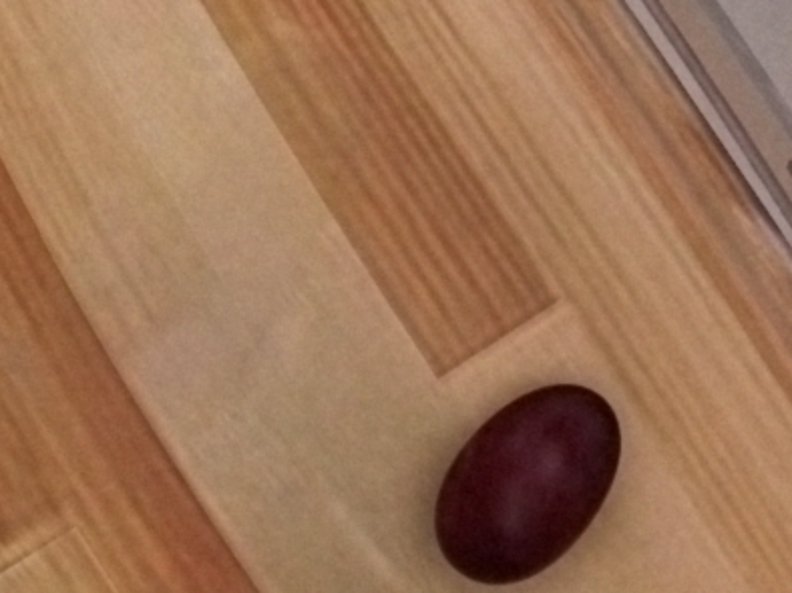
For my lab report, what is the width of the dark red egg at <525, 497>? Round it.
0.03 m
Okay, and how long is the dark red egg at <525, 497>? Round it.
0.05 m
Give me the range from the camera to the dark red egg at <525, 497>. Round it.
0.19 m
